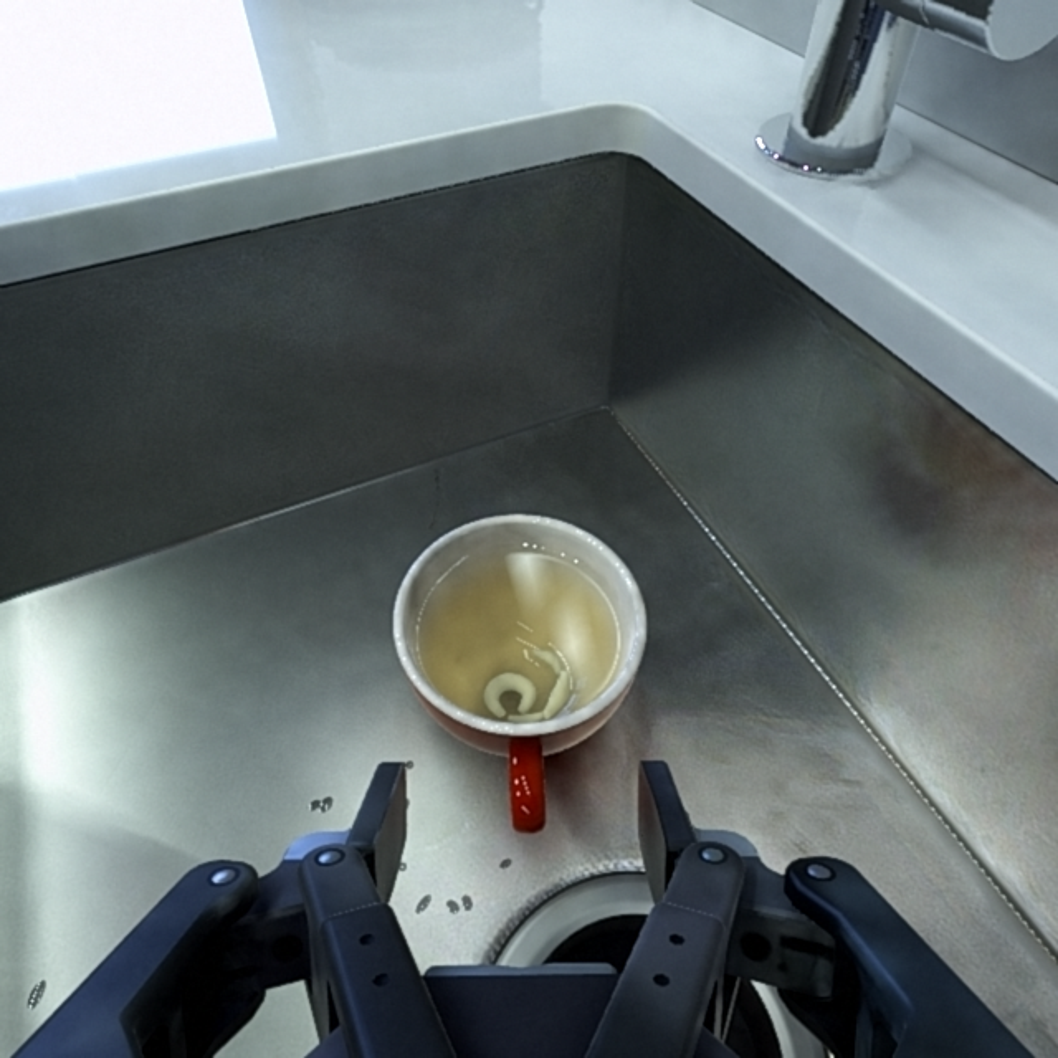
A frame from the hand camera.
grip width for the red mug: 0.089 m
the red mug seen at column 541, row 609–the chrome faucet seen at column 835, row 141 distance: 0.196 m
